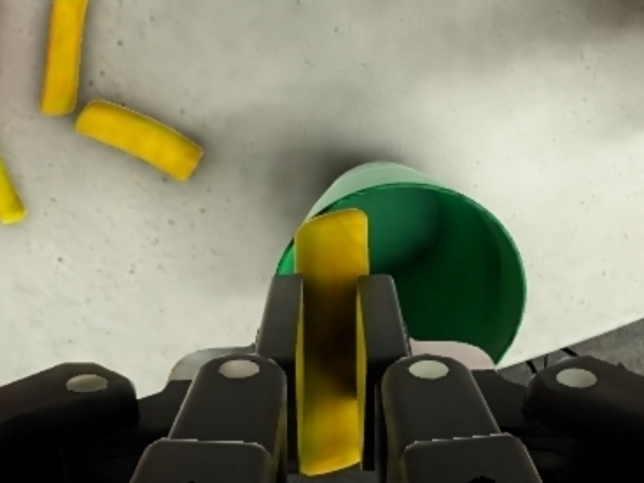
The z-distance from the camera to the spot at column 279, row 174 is 26.6 cm.
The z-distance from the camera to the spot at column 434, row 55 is 24.7 cm.
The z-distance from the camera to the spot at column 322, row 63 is 24.9 cm.
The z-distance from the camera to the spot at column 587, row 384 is 7.4 cm.
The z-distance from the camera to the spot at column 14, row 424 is 6.5 cm.
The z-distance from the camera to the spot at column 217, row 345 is 29.6 cm.
